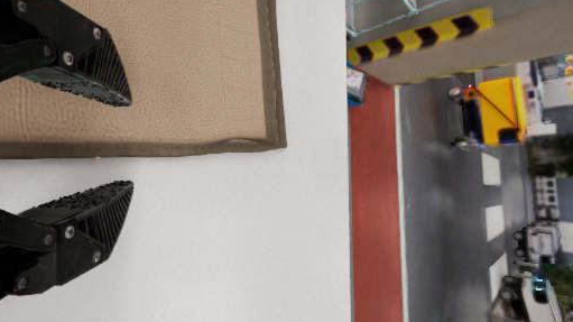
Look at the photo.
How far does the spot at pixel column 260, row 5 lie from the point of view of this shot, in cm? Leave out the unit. 33.1
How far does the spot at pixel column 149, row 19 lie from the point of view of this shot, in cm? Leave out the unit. 23.2
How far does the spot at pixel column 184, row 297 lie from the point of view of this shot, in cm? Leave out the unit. 25.4
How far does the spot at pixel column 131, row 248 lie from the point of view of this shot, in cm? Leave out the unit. 22.1
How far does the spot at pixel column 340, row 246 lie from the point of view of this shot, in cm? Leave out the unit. 44.1
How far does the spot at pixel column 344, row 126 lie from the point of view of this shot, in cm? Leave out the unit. 46.7
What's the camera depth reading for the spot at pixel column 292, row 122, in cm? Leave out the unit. 37.2
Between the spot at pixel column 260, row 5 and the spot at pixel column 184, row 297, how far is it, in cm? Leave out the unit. 28.6
